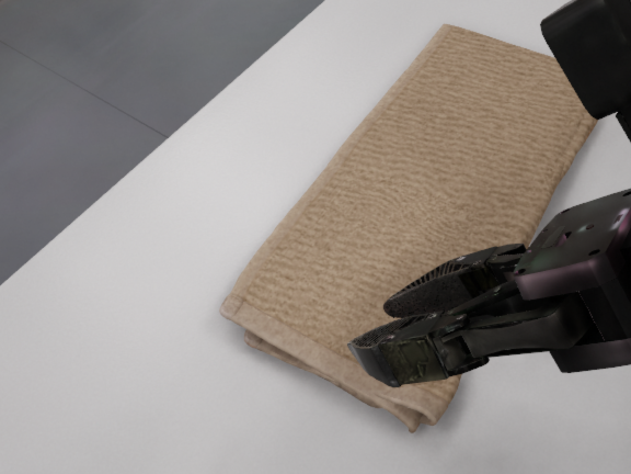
Out of the spot at pixel (170, 317) and the spot at pixel (251, 113), the one further from the camera is the spot at pixel (251, 113).
Measured in 3D, the distance from the spot at pixel (170, 317) to the spot at pixel (524, 151) is 32.0cm.
In the real scene, the spot at pixel (413, 278) and the spot at pixel (44, 106) are separated by 156.2cm, point to point.
In camera coordinates, the spot at pixel (524, 151) has a depth of 63.9cm.
The real-world distance between the spot at pixel (181, 120) and the spot at pixel (251, 113) is approximately 117.8cm.
Of the spot at pixel (44, 106) and the spot at pixel (413, 278), the camera is closer to the spot at pixel (413, 278).
Seen from the camera, the spot at pixel (352, 361) lies at a depth of 52.6cm.
